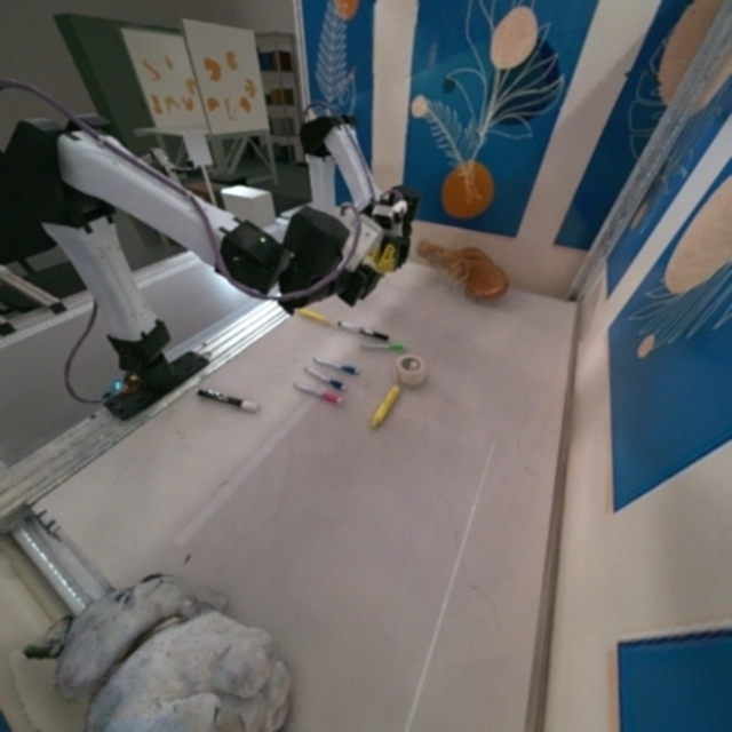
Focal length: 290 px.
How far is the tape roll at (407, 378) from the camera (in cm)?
67.7
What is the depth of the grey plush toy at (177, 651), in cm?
28.3
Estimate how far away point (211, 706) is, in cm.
21.9
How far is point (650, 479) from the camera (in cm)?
30.4
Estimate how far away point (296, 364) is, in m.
0.702
